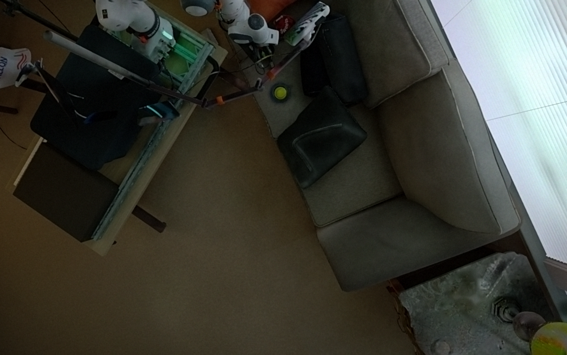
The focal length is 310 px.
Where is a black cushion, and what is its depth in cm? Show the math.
Position in the image: (332, 44)
Opposite edges: (324, 64), (357, 53)
Apparent size = sqrt((357 - 324)**2 + (64 - 53)**2) = 35 px
Physical size ~ 16.1 cm
Distance from the camera = focal length * physical size / apparent size = 310 * 16.1 / 35 = 142.6 cm
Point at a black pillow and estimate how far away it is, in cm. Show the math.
Position in the image: (333, 124)
Opposite edges: (286, 161), (348, 110)
Apparent size = sqrt((348 - 286)**2 + (161 - 110)**2) = 80 px
Physical size ~ 40.5 cm
Distance from the camera = focal length * physical size / apparent size = 310 * 40.5 / 80 = 156.9 cm
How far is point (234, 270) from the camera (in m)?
2.225
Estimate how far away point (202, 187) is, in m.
2.225
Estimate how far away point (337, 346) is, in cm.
218.2
